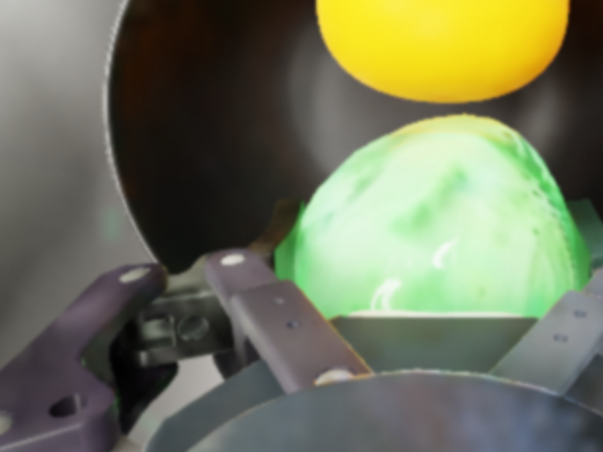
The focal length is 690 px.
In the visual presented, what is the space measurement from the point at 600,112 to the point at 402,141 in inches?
3.81

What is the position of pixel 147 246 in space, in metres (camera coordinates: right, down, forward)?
(-0.045, 0.005, 0.225)

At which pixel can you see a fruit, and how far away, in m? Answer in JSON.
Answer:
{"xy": [440, 28], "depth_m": 0.170}

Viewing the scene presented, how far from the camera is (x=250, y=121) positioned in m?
0.261

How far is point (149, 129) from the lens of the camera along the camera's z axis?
0.229 meters

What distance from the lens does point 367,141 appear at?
26.4 cm

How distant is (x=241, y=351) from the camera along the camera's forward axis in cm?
13.9

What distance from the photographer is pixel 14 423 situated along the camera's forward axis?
0.375ft

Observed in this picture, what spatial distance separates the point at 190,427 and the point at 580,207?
4.60 inches

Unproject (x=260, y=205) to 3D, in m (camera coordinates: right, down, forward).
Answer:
(-0.013, -0.009, 0.265)

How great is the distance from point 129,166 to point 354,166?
0.078 meters

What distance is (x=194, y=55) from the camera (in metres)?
0.237

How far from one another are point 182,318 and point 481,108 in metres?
0.146

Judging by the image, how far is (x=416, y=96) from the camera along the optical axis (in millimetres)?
205

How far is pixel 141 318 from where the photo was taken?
0.155m
